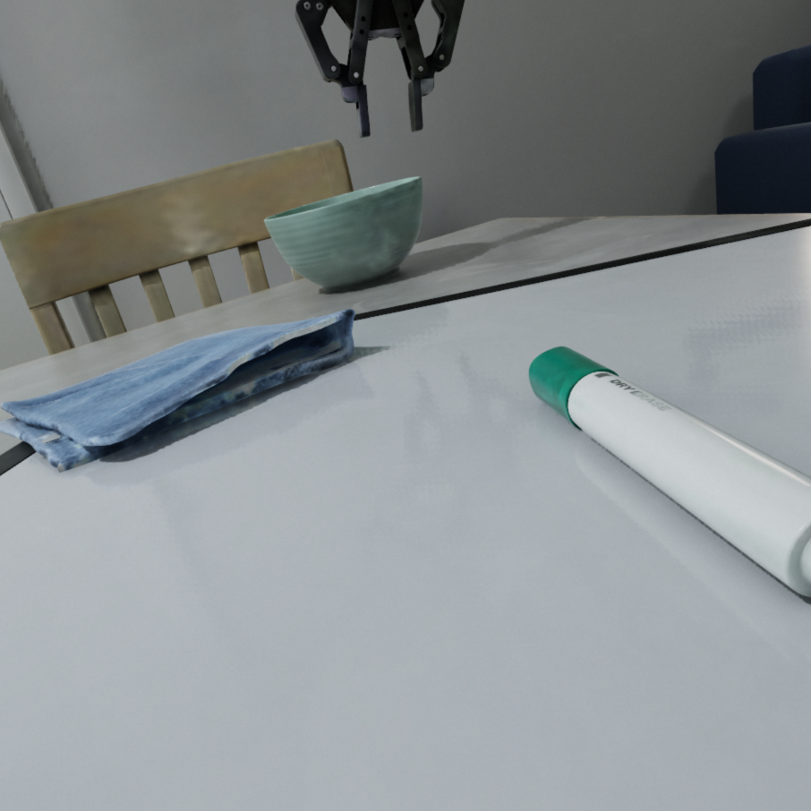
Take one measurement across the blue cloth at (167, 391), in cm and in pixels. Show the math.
True span ≈ 17.4 cm
Edges: (23, 440), (351, 330)
Span in pixels = √((351 - 23)² + (440 - 330)²) = 346 px
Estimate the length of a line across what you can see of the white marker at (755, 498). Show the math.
True span ≈ 1.9 cm
Edges: (731, 543), (777, 459)
Span in pixels = √((777 - 731)² + (543 - 459)²) = 96 px
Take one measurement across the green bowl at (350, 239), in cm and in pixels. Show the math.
True span ≈ 12.9 cm
Edges: (283, 258), (421, 221)
Span in pixels = √((421 - 283)² + (258 - 221)²) = 143 px
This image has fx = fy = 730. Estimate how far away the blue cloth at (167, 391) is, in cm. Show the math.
Depth = focal length · true span / span in pixels = 730 · 17.4 / 346 = 36.7 cm
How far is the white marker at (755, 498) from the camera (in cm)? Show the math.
Depth = focal length · true span / span in pixels = 730 · 1.9 / 96 = 14.4 cm
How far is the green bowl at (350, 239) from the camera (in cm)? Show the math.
Depth = focal length · true span / span in pixels = 730 · 12.9 / 143 = 65.9 cm
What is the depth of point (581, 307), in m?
0.358
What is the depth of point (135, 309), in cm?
215.5
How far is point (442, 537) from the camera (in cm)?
18.5
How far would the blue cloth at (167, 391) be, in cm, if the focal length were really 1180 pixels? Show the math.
Depth = focal length · true span / span in pixels = 1180 · 17.4 / 346 = 59.3 cm
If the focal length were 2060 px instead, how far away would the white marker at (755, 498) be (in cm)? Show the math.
Depth = focal length · true span / span in pixels = 2060 · 1.9 / 96 = 40.8 cm
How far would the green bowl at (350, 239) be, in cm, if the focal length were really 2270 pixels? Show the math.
Depth = focal length · true span / span in pixels = 2270 · 12.9 / 143 = 204.8 cm
